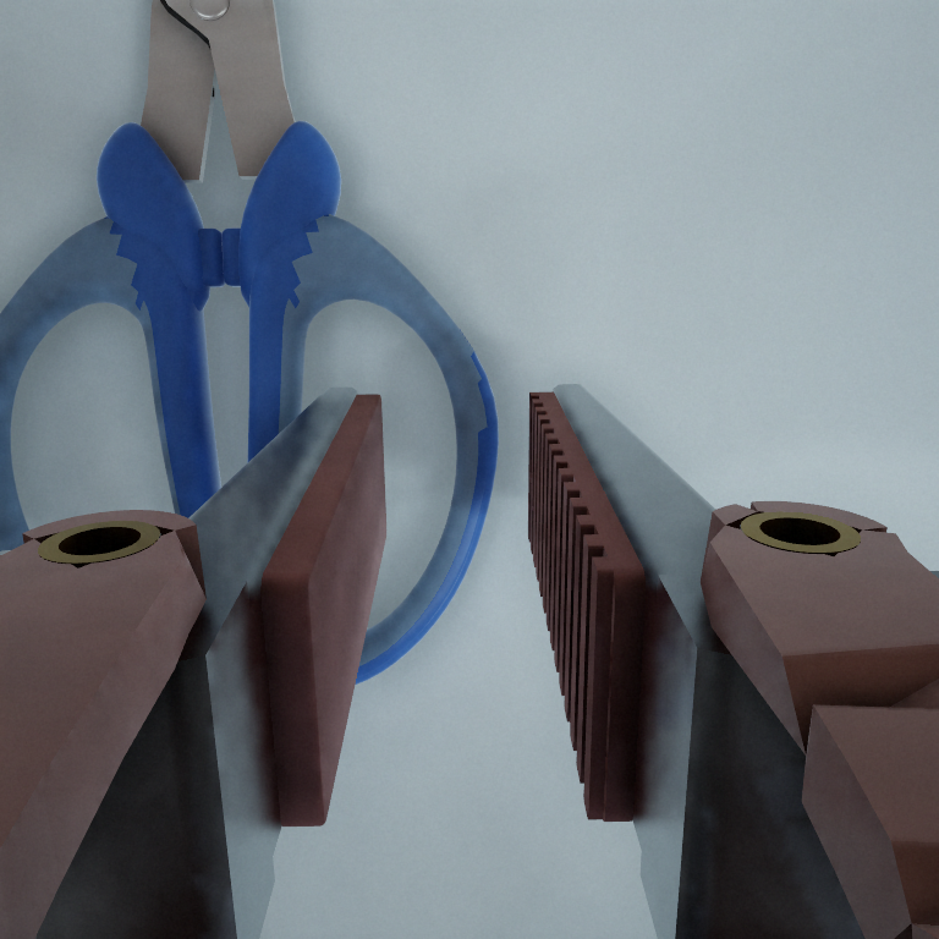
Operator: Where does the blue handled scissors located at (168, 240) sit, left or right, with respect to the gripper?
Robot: Left
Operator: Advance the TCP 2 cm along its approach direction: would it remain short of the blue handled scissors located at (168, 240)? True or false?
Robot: False
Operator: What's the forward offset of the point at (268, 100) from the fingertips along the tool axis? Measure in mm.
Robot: ~16 mm
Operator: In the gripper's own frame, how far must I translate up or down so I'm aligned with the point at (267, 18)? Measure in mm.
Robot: 55 mm up
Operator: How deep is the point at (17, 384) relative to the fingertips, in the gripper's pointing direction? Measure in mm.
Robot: ~12 mm
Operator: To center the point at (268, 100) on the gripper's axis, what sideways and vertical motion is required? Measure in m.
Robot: 0.024 m left, 0.045 m up
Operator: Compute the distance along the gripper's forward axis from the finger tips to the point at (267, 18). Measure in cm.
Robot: ~1.8 cm
